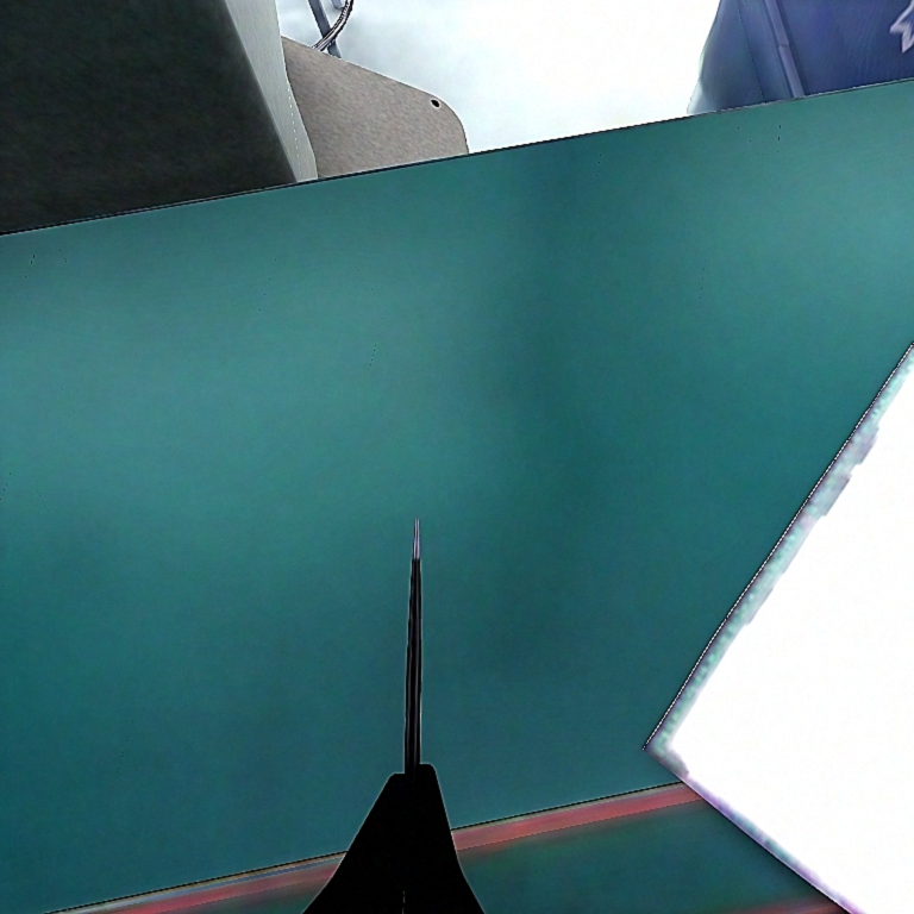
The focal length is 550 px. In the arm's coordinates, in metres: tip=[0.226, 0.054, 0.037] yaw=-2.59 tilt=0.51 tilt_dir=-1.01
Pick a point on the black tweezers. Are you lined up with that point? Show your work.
Black tweezers: at (415, 667)
Spot straight below the gripper: (414, 787)
Error right in the image: about 0.001 m
Error up in the image: about 0.026 m
Image right, in the arm's axes = (cos(yaw), sin(yaw)) = (cos(-2.59), sin(-2.59)) = (-0.852, -0.524)
Image up, in the arm's axes = (-sin(yaw), cos(yaw)) = (0.524, -0.852)
Move = error right * image right + error up * image up = 0.001 * (-0.852, -0.524) + 0.026 * (0.524, -0.852) = (0.013, -0.023) m
New position = tip + move = (0.226, 0.054) + (0.013, -0.023) = (0.239, 0.031) m
Distance to move = sqrt(0.013^2 + (-0.023)^2) = 0.026 m
Lined up (within 0.02 m)? 0.026 >= 0.02, so no
